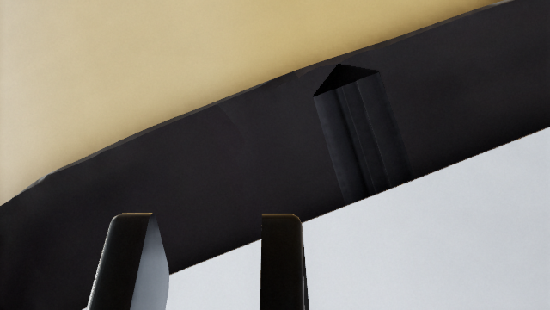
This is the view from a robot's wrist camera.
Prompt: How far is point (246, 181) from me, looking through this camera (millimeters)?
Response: Approximately 163 mm

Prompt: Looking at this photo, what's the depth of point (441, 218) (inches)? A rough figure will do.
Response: Approximately 5 in

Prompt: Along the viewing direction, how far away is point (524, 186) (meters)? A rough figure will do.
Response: Approximately 0.12 m

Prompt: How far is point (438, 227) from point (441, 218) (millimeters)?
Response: Approximately 2 mm

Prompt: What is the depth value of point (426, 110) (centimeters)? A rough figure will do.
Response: Approximately 14 cm

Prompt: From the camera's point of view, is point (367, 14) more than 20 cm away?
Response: No

